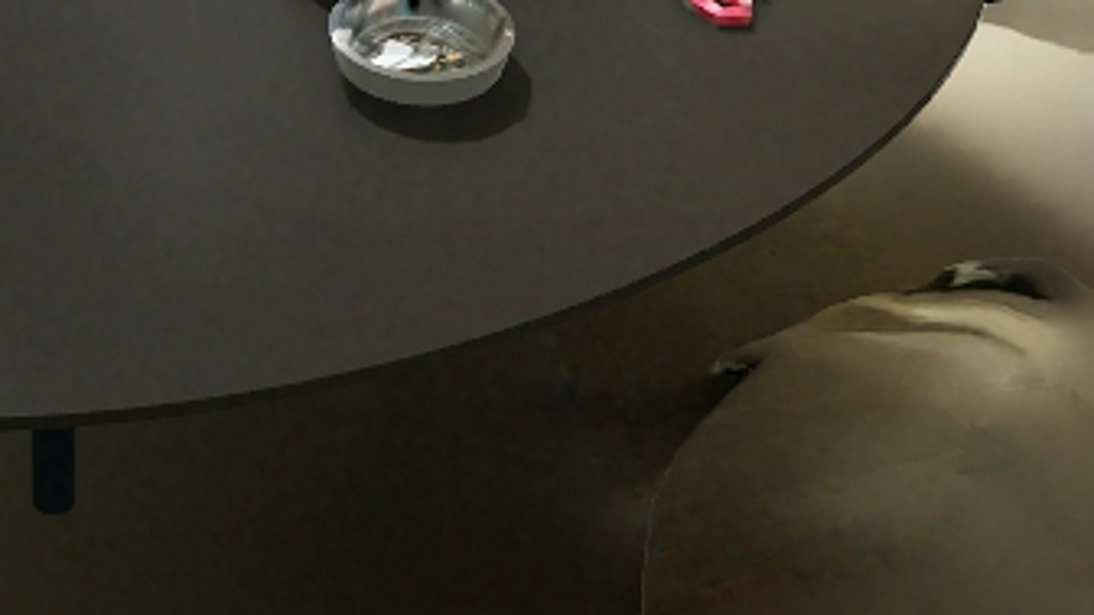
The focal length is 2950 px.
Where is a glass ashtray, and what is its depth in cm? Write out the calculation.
Location: (450, 40)
Opposite edges: (332, 40), (514, 40)
Span in pixels = 514 - 332 = 182 px
Physical span ≈ 10.1 cm
Depth = focal length · physical span / span in pixels = 2950 · 10.1 / 182 = 163.7 cm
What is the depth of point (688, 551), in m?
1.80
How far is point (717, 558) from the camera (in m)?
1.79
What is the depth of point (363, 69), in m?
1.61
